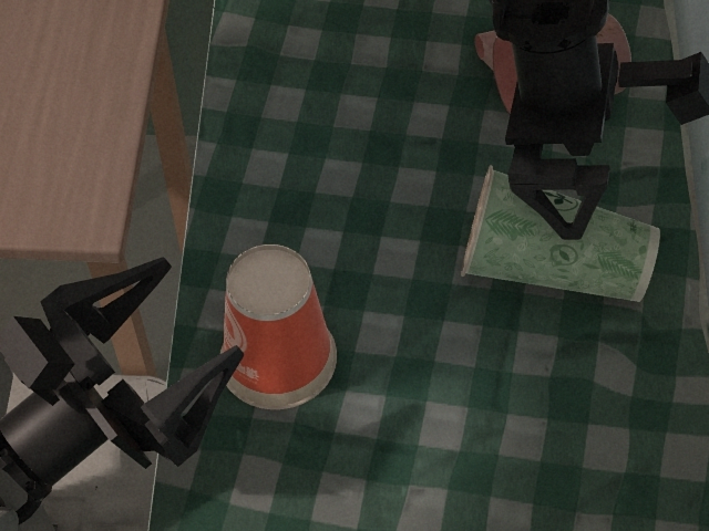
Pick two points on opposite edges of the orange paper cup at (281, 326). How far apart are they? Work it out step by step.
Real size ≈ 7.7 cm
Edge pixels: (223, 326), (326, 326)
Size in pixels = 326 − 223 = 103 px
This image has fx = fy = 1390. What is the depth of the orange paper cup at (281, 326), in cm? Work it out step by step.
Distance = focal length × real size ÷ size in pixels = 1390 × 7.7 ÷ 103 = 103.9 cm
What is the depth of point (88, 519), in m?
1.528
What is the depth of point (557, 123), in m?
0.949
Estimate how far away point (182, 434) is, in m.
0.925
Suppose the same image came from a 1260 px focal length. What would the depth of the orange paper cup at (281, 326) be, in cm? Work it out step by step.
Distance = focal length × real size ÷ size in pixels = 1260 × 7.7 ÷ 103 = 94.2 cm
